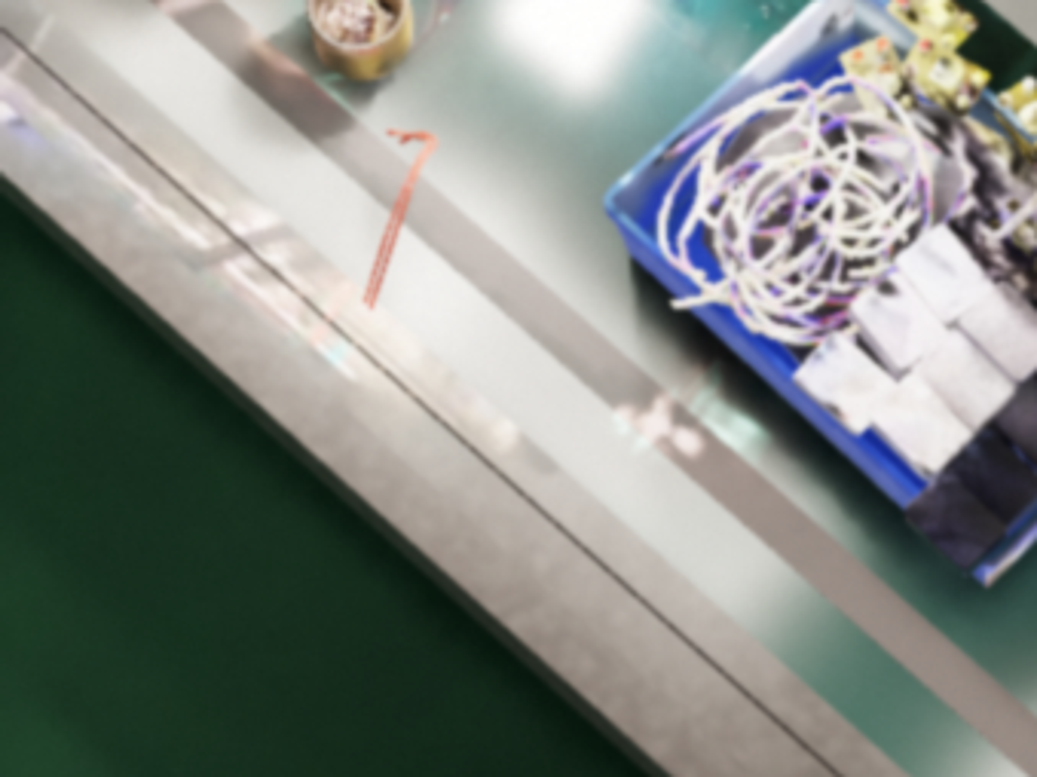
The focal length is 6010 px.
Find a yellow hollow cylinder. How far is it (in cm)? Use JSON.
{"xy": [377, 38], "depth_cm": 464.1}
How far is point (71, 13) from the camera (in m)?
4.679
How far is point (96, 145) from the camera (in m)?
4.638
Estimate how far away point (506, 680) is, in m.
5.239
